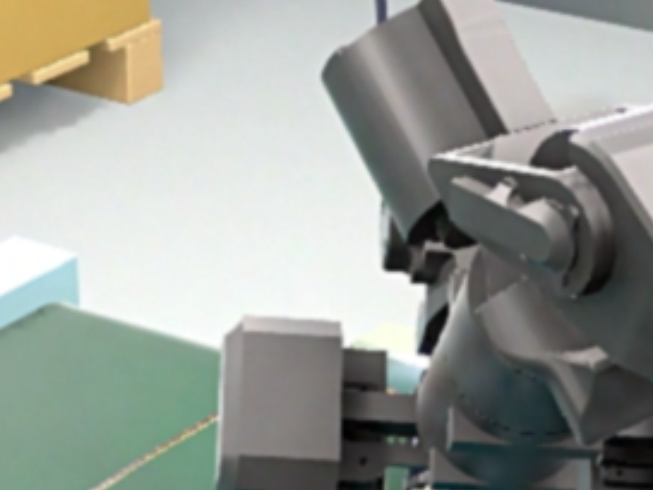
[request] Which sits in front relative to the camera, the spot at (10, 363) or the spot at (608, 455)?
[reply] the spot at (608, 455)
[request] Tell me the distance from the viewpoint to the spot at (567, 270). (Unit: inches)
[reply] 30.7 in
[request] I want to know how far the spot at (505, 445) is from the camera. (Unit: inches)
[reply] 34.8 in
[request] Camera-to-spot at (582, 246) range? (Unit: inches)
[reply] 30.5 in
